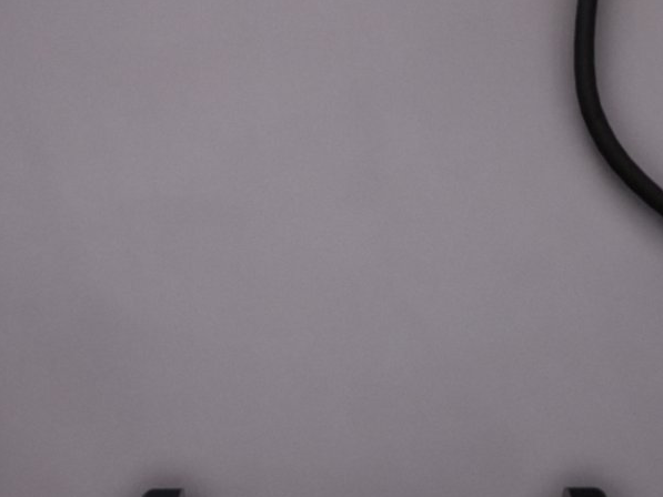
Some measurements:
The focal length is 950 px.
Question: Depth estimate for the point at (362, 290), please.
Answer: Looking through the camera, the point at (362, 290) is about 167 millimeters away.

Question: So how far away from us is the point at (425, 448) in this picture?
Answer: Seen from the camera, the point at (425, 448) lies at a depth of 163 millimeters.

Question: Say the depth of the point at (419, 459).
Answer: Measured from the camera, the point at (419, 459) is 163 millimeters away.

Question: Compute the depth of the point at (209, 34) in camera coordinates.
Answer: Looking through the camera, the point at (209, 34) is about 173 millimeters away.

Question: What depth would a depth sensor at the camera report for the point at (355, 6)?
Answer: The scene depth at the point at (355, 6) is 173 millimeters.

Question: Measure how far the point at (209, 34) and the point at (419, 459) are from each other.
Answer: The point at (209, 34) and the point at (419, 459) sit about 84 millimeters from each other.

